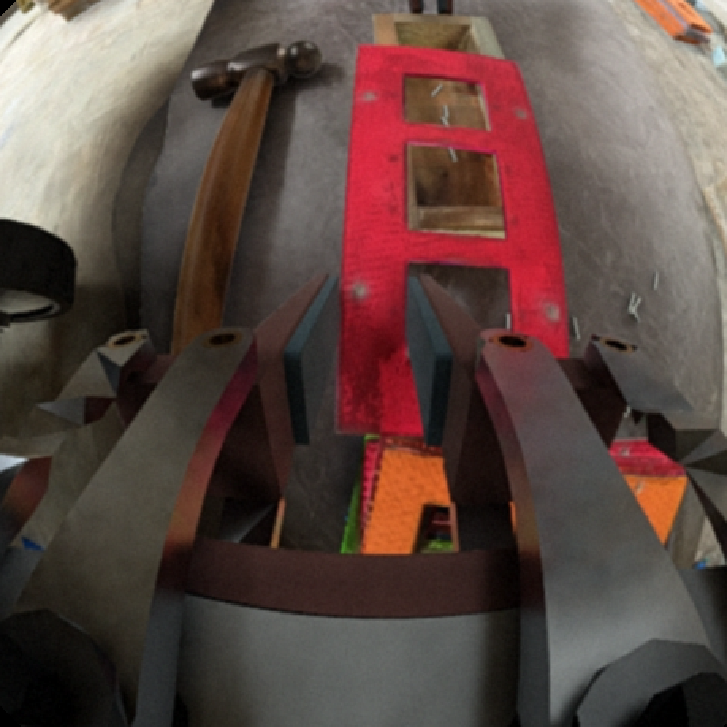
Question: Which lies at a shorter distance from the camera: the wooden handled hammer located at (219, 79) or the red frame panel located at (382, 148)? Format: JSON
Answer: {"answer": "red frame panel"}

Question: So how far away from us is the surface at (398, 198) in this picture (cm)? Format: JSON
Answer: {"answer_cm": 11.6}

Question: Depth reading at the surface at (456, 298) (cm)? Format: JSON
Answer: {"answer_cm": 18.9}

Question: At what distance from the camera does the surface at (213, 201) appear (cm)? Format: JSON
Answer: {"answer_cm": 16.8}

Question: depth of the surface at (645, 477)
[cm] Format: JSON
Answer: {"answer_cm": 13.4}

Question: Let me know the depth of the surface at (507, 83). [cm] Format: JSON
Answer: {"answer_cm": 11.9}

Question: Give me the range from the camera to the surface at (542, 521). [cm] Format: JSON
Answer: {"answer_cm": 1.8}

Question: Depth reading at the surface at (515, 151) (cm)? Format: JSON
Answer: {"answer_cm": 11.7}

